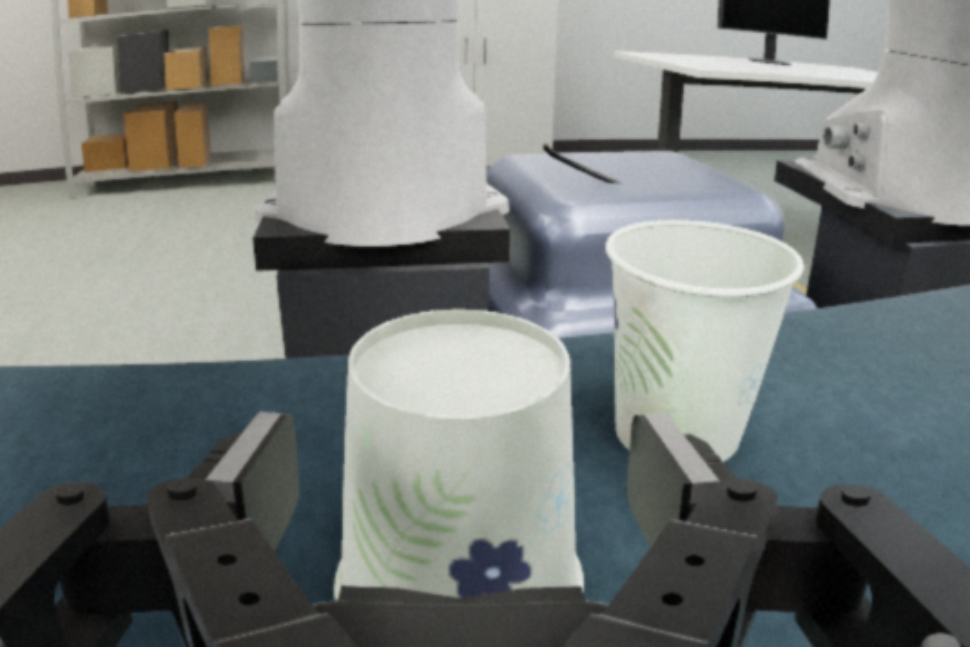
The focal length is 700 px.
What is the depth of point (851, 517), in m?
0.091
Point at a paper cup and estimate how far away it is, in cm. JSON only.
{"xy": [704, 301], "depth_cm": 22.2}
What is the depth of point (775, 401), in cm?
30.2
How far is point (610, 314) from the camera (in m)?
0.505
